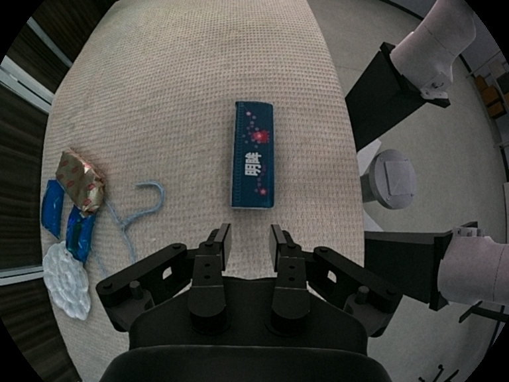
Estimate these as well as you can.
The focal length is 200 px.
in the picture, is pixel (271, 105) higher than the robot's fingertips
Yes.
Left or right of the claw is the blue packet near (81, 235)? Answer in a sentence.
For the blue packet near (81, 235), it's left.
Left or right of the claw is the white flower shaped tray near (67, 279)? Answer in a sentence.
For the white flower shaped tray near (67, 279), it's left.
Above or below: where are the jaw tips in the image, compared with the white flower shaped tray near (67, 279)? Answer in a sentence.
In the image, the jaw tips are above the white flower shaped tray near (67, 279).
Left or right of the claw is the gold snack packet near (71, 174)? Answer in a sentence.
For the gold snack packet near (71, 174), it's left.
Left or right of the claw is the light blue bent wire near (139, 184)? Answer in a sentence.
For the light blue bent wire near (139, 184), it's left.
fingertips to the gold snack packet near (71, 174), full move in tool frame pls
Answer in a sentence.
Using the gripper's own axes, the move from the fingertips to the gold snack packet near (71, 174) is 33.1 cm left, 4.7 cm up and 11.1 cm forward.
